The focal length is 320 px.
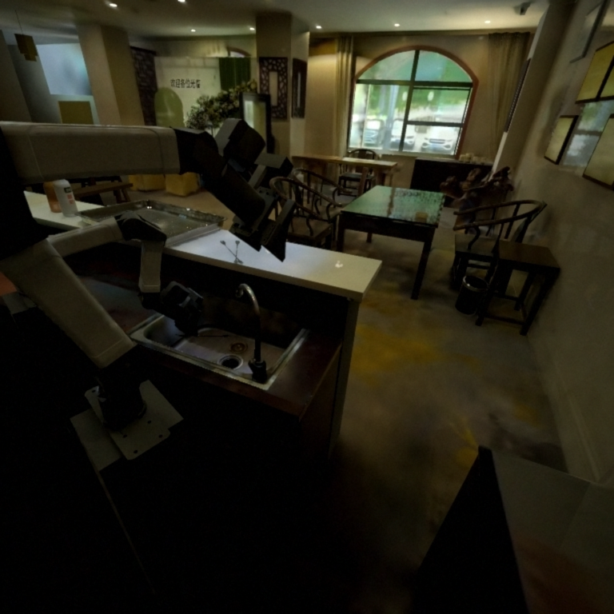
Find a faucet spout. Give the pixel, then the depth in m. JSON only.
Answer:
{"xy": [258, 341], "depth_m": 0.935}

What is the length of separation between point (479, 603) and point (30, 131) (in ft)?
3.333

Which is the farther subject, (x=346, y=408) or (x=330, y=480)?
(x=346, y=408)

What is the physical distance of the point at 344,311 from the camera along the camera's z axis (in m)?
1.147

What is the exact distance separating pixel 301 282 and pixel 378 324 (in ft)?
5.709

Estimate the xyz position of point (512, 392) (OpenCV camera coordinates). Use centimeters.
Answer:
(132.4, 55.5, 209.7)

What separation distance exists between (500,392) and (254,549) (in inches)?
67.51

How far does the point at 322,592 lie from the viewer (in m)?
1.175

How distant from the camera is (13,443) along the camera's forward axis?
1.623 meters

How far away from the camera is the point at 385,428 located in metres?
1.807

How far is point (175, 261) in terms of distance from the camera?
4.981 feet

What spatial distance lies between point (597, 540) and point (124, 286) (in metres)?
1.734

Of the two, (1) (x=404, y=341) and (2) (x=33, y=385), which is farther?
(1) (x=404, y=341)

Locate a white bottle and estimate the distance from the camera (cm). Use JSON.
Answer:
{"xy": [66, 204], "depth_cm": 151.8}

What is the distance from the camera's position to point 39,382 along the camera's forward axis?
1.637m

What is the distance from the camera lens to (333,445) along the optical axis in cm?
166.8

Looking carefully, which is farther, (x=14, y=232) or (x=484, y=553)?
(x=484, y=553)

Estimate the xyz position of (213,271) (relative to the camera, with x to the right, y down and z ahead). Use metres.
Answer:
(-0.416, -0.159, 1.451)

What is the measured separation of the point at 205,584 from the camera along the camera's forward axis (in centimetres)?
88.8
